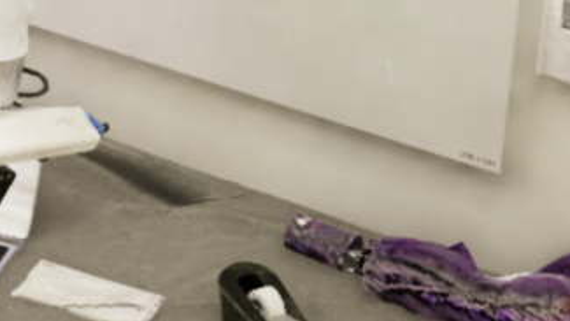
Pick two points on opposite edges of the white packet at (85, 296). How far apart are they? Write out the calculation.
Actual span ≈ 14.1 cm
Edge pixels: (26, 278), (152, 316)
Span in the image = √((152 − 26)² + (316 − 278)²) = 132 px
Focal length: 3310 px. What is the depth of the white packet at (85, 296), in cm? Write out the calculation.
Distance = focal length × actual span ÷ span in the image = 3310 × 14.1 ÷ 132 = 353.6 cm
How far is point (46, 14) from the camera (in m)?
3.490
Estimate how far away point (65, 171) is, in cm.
353.1
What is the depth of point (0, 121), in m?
2.830
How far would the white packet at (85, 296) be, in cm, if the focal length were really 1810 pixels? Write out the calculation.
Distance = focal length × actual span ÷ span in the image = 1810 × 14.1 ÷ 132 = 193.3 cm
